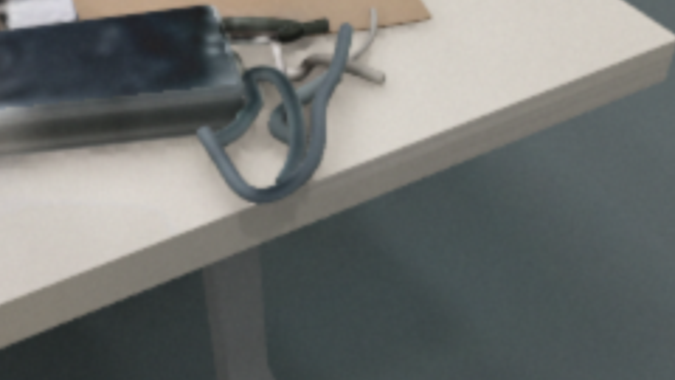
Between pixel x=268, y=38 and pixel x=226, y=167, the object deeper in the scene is pixel x=268, y=38.
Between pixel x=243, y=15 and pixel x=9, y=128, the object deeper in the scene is pixel x=243, y=15.
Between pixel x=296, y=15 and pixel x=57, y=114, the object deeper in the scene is pixel x=296, y=15.
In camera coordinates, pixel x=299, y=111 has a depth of 68.5 cm.
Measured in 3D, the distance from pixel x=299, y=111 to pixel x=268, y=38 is 8.9 cm.
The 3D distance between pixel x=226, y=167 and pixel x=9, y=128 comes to 14.4 cm.
